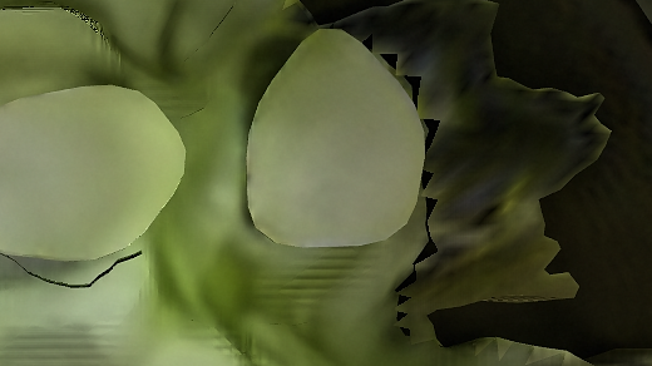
Question: Could you check if the green slice located at (x=350, y=133) is closer to the camera than 3 in?
Answer: no

Question: Could you check if the surface at (x=523, y=285) is closer to the camera than 3 in?
Answer: no

Question: Could you check if the surface at (x=488, y=216) is closer to the camera than 8 in?
Answer: yes

Question: Could you check if the surface at (x=552, y=336) is closer to the camera than 7 in?
Answer: yes

